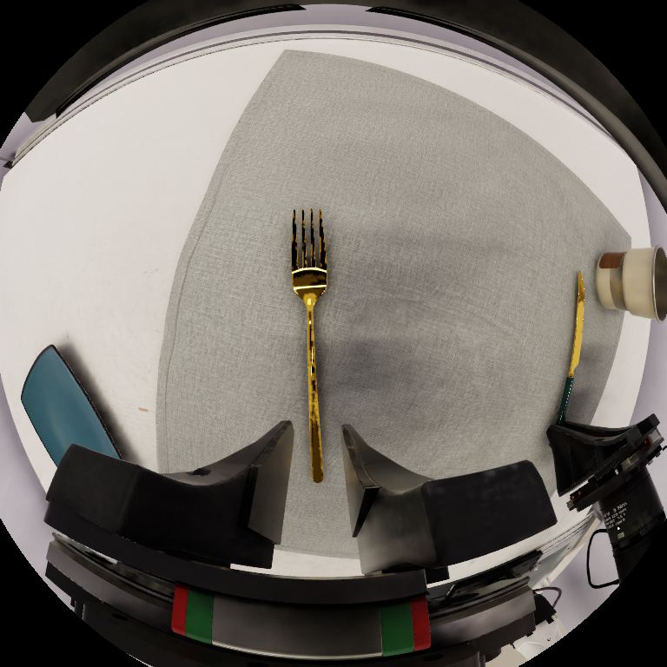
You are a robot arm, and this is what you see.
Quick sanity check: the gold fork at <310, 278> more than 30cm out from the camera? No.
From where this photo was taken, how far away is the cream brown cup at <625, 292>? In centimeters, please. Maybe 13.9cm.
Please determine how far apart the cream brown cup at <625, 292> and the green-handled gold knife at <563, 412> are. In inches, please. Best guess: 5.6in.
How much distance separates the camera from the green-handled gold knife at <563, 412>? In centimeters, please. About 19.6cm from the camera.
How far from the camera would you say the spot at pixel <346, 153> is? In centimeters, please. I'd say 16.1cm.
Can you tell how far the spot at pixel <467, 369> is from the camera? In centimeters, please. Roughly 19.2cm from the viewpoint.
